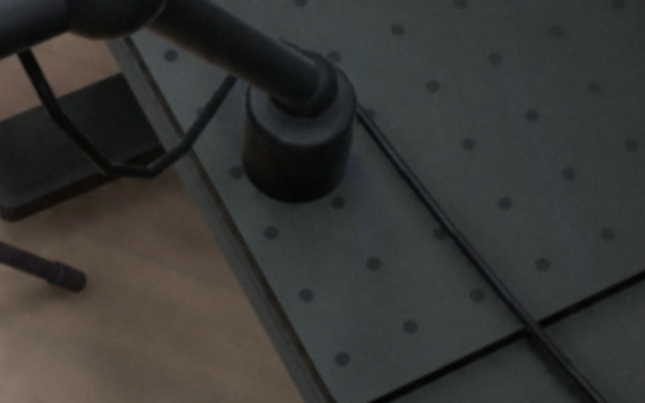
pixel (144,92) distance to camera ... 36.6 inches
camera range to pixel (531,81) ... 36.4 inches
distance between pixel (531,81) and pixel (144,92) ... 6.3 inches
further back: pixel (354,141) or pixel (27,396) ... pixel (27,396)
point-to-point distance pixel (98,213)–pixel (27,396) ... 6.4 inches
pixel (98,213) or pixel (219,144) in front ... pixel (219,144)
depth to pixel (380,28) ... 36.7 inches
